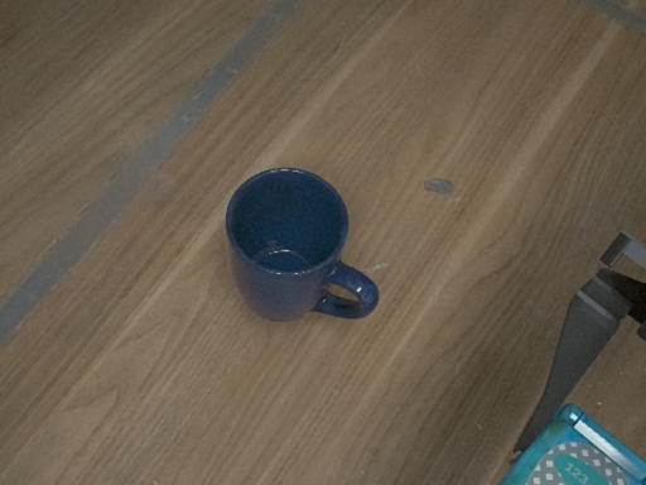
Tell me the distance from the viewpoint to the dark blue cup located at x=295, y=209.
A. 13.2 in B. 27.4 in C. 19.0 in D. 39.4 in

B

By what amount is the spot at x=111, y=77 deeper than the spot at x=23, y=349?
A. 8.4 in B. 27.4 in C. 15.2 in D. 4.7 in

D

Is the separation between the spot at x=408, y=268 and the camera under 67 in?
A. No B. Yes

B

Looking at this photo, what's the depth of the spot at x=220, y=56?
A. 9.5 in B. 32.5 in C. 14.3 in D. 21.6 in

B

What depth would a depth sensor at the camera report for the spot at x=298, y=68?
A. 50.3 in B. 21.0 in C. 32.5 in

C

